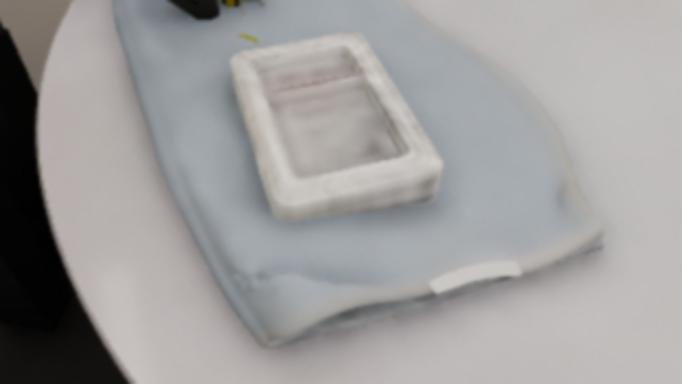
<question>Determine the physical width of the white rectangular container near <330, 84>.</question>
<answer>Around 0.077 meters.</answer>
